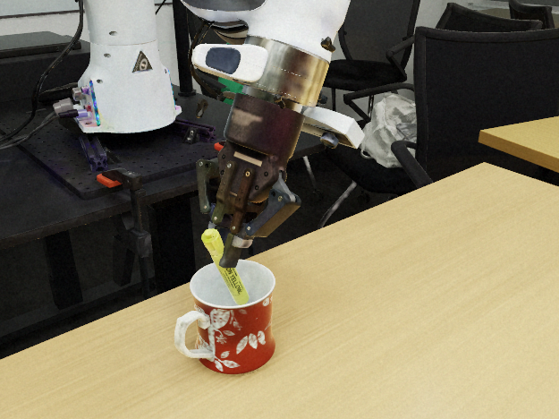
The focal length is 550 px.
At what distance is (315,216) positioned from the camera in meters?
2.544

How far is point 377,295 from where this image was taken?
0.733m

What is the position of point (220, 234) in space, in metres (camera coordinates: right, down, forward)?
(-0.062, 0.026, 0.576)

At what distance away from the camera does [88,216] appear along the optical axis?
0.768m

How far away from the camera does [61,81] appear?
1.355 m

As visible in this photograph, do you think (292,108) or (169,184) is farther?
(169,184)

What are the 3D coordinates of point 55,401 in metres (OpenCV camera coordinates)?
(-0.230, 0.198, 0.565)

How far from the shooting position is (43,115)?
1.146 meters

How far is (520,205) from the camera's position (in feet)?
3.212

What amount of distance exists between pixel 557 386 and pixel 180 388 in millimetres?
403

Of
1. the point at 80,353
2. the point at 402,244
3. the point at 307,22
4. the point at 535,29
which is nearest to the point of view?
the point at 307,22

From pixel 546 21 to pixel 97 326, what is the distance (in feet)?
6.712

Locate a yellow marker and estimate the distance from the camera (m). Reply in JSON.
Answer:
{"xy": [232, 281], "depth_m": 0.596}

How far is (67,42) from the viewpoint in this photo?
138.5cm

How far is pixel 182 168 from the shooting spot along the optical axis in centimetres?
89.6

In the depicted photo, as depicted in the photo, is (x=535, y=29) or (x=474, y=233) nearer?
(x=474, y=233)

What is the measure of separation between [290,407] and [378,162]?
4.529ft

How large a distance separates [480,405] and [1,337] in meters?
1.533
